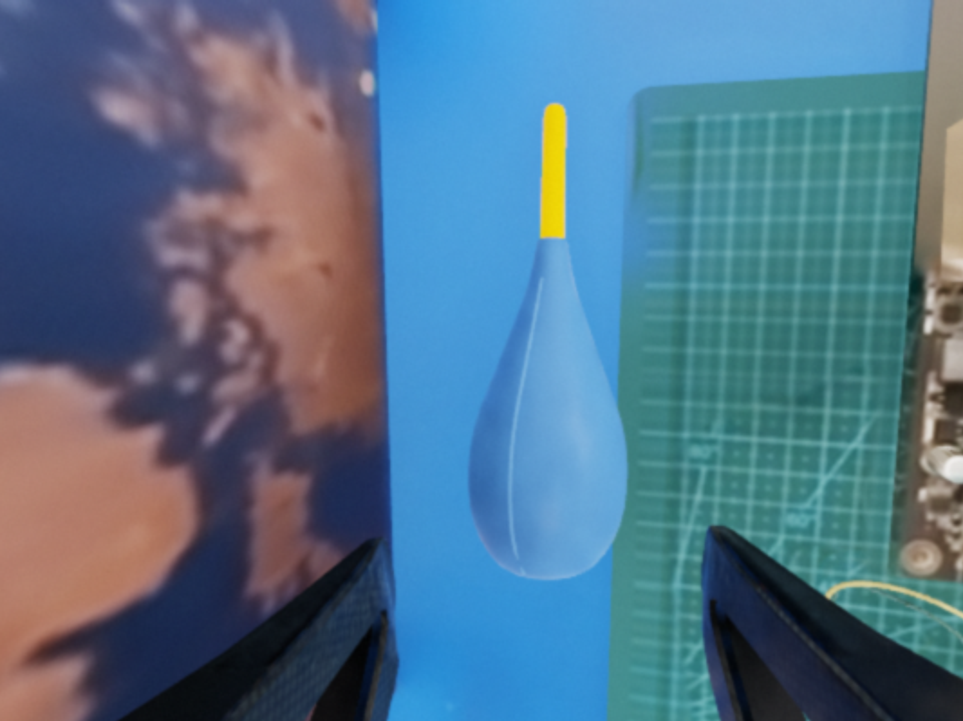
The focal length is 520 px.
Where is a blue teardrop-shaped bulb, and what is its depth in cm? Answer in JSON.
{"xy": [532, 476], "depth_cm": 12.9}
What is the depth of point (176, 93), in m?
0.092
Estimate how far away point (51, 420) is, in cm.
7.3
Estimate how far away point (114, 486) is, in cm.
8.2
